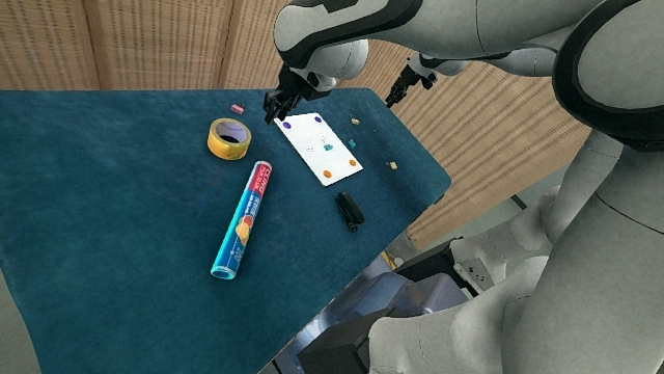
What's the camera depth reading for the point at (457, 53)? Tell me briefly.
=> It's 0.300 m away.
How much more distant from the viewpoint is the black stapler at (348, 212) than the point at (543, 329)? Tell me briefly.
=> The black stapler at (348, 212) is farther by 0.449 m.
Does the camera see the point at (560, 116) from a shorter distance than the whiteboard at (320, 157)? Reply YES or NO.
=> NO
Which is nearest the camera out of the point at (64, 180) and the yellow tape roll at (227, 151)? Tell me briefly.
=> The point at (64, 180), it seems.
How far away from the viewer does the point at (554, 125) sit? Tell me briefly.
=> Around 1.233 m.
